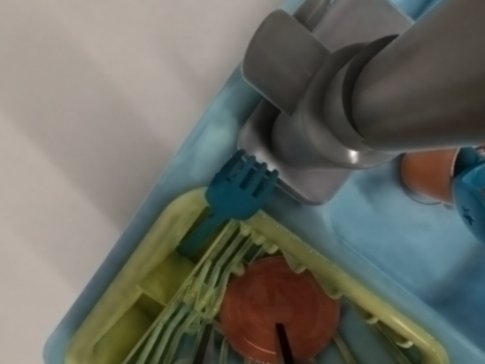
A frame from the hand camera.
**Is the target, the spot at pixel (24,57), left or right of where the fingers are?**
From what I can see, left.

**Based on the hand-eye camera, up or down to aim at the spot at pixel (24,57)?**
Nudge it up.

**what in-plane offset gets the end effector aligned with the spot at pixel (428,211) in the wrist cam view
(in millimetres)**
I'd say 161 mm right and 93 mm up.

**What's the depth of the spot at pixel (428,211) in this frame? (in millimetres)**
Looks like 155 mm.

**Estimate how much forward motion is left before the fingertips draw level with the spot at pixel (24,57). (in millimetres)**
The spot at pixel (24,57): 20 mm.

